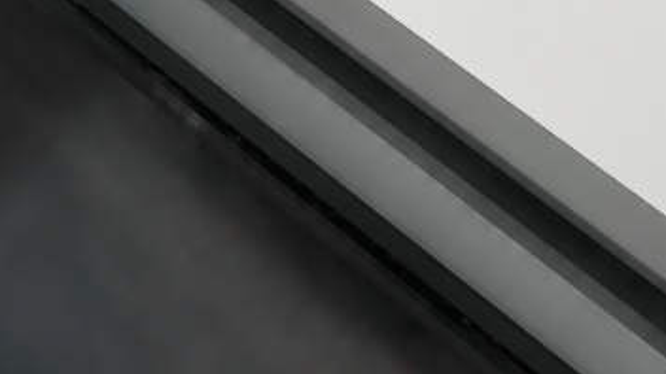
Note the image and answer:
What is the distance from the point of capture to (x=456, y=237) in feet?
0.237

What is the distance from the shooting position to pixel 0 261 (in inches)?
3.38

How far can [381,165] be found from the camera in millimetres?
74

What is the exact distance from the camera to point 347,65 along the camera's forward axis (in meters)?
0.083

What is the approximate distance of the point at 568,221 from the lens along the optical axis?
0.075m

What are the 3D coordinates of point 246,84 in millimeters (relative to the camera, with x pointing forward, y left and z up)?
(76, 9, 11)

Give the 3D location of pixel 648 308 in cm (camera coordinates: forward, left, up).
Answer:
(7.8, -3.3, -1.3)

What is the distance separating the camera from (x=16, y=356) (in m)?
0.082

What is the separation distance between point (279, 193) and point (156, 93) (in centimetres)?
2.1

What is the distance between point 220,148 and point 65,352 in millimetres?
32

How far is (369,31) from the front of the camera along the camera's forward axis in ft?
0.263

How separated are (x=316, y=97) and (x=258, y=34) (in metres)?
0.014

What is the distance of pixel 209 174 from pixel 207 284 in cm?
1.5

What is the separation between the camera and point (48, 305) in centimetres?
8.5

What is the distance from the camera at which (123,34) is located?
0.272ft

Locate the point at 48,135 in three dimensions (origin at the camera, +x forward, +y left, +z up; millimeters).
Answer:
(93, 38, 7)
